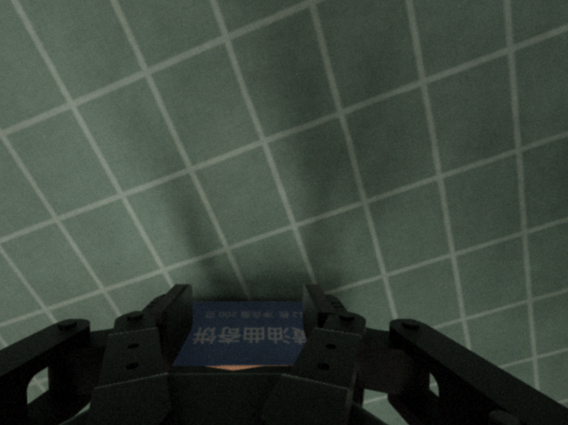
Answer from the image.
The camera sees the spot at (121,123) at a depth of 0.14m.
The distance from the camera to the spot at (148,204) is 0.16m.
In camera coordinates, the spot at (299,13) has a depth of 0.13m.
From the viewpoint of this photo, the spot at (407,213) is 0.17m away.
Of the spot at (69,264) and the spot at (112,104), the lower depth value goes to the spot at (112,104).
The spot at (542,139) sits 0.16m from the camera.
